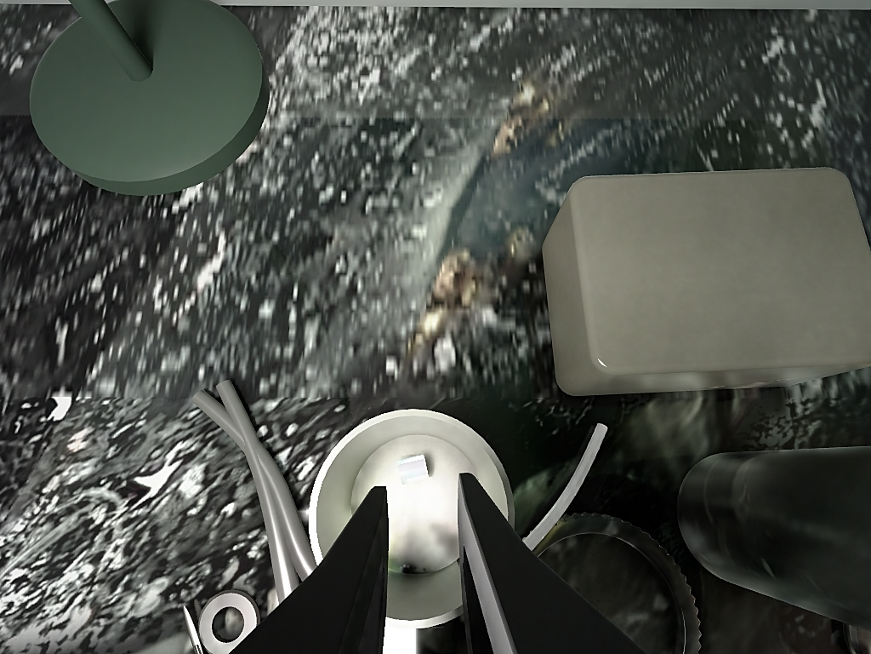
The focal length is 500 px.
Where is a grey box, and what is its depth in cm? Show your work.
Location: (634, 269)
Opposite edges: (702, 172), (712, 389)
Apparent size = √((712 − 702)² + (389 − 172)²) = 217 px
Physical size ≈ 8.2 cm
Distance from the camera = focal length × physical size ÷ apparent size = 500 × 8.2 ÷ 217 = 18.9 cm
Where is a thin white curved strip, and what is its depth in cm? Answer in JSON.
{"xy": [546, 524], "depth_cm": 18.6}
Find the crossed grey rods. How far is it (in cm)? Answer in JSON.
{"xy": [273, 500], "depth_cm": 19.2}
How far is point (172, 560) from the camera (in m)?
0.194
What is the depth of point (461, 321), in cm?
22.2
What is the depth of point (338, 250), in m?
0.230
